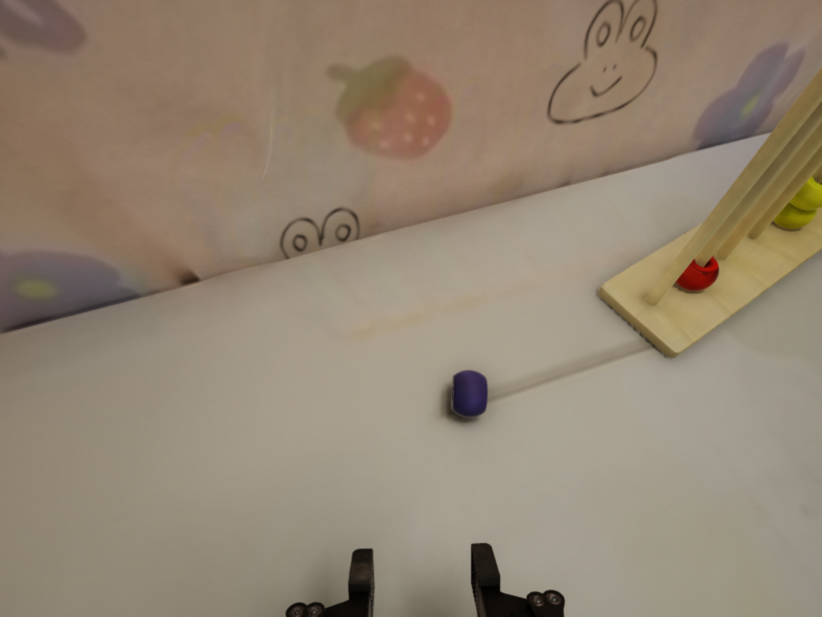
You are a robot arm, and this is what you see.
Input: Report the distance the wooden bead post stand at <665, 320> lies ahead of the fingertips along the gripper's heading. Use m.
Output: 0.146 meters
Input: To line the hand up with the wooden bead post stand, how far left or right, and how far up or down? Use m.
Output: Right by 0.177 meters and up by 0.068 meters
Input: Tell me whether the spot at <645, 262> sits left of the fingers.
Output: No
Input: How far off are the gripper fingertips from the spot at <796, 102>? Use m.
Output: 0.256 meters
Input: Using the camera on my hand, how far up or down is the spot at <811, 164> from where I point? Use m.
Output: Up by 0.173 meters
Input: How deep is the spot at <811, 164> relative to the fingertips, in the gripper's pointing direction? Use m.
Output: 0.151 meters
Input: Still short of the spot at <645, 262> after the jaws advance 0.4 meters straight ahead?
Output: No
